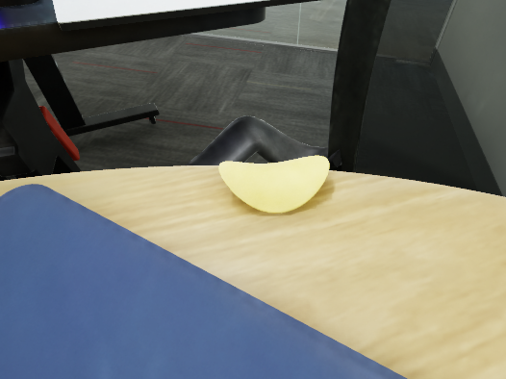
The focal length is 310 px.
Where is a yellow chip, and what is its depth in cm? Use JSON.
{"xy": [283, 185], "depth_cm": 14.8}
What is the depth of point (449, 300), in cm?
11.9
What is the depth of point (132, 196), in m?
0.146
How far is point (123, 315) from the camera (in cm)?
9.5
